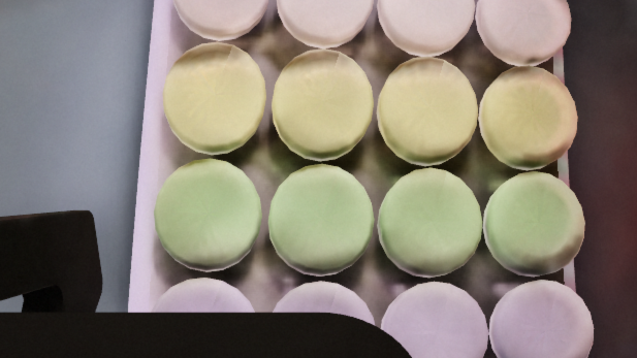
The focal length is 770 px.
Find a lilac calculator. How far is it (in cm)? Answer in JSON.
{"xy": [315, 77], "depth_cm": 14.4}
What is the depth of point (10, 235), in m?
0.095
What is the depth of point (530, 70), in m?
0.151
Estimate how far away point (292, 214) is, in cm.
13.6
